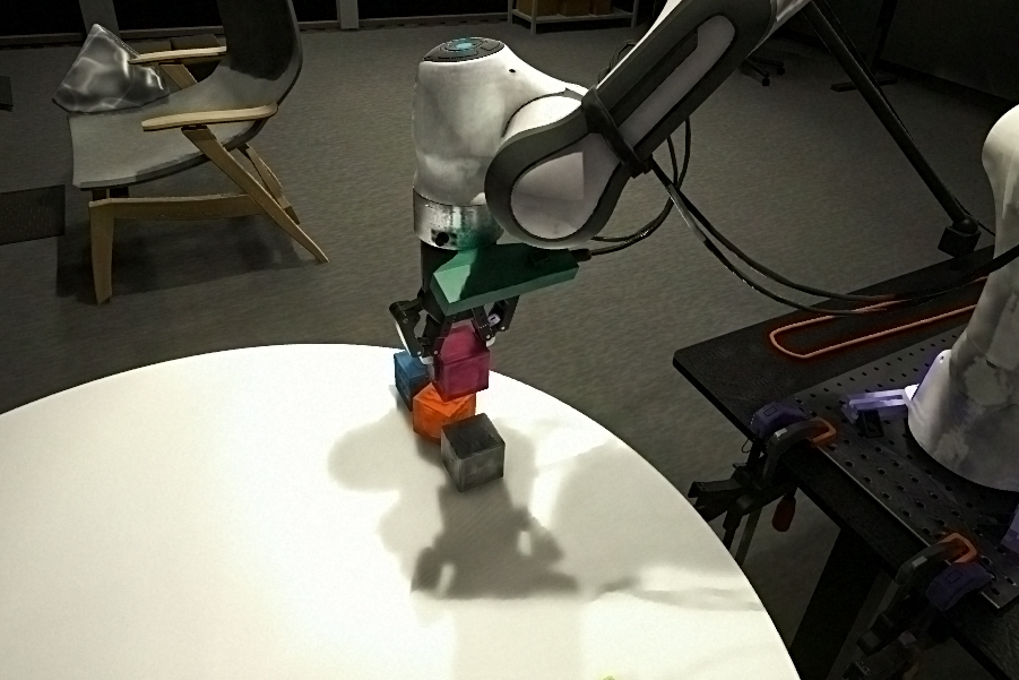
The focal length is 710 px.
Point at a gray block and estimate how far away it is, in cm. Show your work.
Position in the image: (461, 438)
Edge pixels: (461, 419), (485, 482)
Span in pixels = sqrt((485 - 461)**2 + (482 - 419)**2) = 67 px
Physical span ~ 7.4 cm
Distance from the camera = focal length * physical span / span in pixels = 710 * 7.4 / 67 = 78.4 cm
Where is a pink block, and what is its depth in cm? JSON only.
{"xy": [460, 358], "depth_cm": 74.1}
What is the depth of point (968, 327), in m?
0.77
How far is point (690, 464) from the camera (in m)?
1.83
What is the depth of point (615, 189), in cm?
52.8
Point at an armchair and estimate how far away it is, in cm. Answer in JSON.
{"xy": [265, 49], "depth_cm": 236.7}
